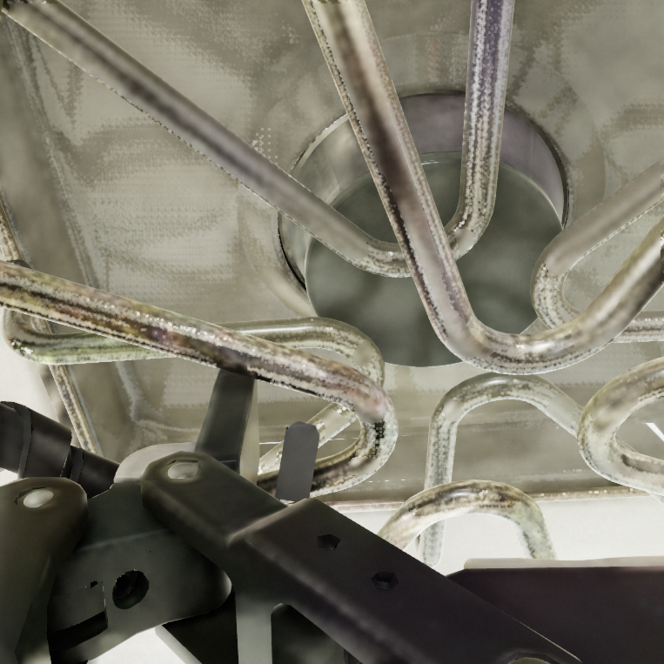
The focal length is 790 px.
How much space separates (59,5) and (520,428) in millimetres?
208

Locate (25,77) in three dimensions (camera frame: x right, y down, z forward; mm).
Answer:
(-74, -62, 192)

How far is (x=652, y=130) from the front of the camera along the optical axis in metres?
0.208

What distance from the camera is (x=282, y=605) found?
0.091 m

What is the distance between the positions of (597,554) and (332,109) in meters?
0.206

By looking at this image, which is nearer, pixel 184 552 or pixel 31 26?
pixel 184 552

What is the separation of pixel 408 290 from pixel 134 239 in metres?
0.082

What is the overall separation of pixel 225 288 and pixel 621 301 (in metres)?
0.137

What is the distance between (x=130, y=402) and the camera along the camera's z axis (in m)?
0.270

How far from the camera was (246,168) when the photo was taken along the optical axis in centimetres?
14.9

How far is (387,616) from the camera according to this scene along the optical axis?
78mm

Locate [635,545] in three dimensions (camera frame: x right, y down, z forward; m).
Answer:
(0.116, 0.081, 0.301)

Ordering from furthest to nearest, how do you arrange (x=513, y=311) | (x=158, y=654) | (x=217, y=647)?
(x=158, y=654) → (x=513, y=311) → (x=217, y=647)

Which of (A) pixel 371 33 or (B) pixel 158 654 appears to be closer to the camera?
(A) pixel 371 33

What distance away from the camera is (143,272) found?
234 mm

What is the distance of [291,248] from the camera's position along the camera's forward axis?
219 millimetres

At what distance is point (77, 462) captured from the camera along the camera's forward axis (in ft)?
0.439
